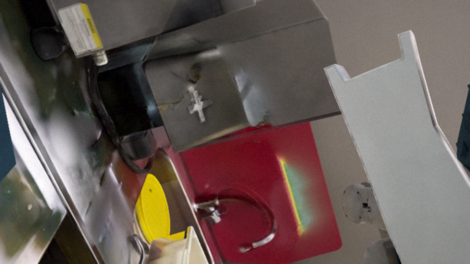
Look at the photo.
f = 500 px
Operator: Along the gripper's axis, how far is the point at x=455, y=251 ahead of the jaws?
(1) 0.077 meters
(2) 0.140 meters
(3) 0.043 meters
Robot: (2)
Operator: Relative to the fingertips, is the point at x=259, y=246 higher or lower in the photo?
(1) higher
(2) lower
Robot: (2)
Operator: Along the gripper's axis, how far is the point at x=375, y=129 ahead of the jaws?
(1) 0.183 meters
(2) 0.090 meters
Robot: (1)
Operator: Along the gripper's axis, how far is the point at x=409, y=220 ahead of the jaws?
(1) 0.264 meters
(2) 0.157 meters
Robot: (2)
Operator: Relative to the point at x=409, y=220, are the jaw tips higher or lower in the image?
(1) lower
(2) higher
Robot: (2)
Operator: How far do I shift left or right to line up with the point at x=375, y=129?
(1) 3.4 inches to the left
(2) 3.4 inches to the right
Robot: (2)
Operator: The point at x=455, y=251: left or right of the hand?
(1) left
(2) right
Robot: (2)
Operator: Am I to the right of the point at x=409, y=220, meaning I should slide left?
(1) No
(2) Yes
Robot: (1)
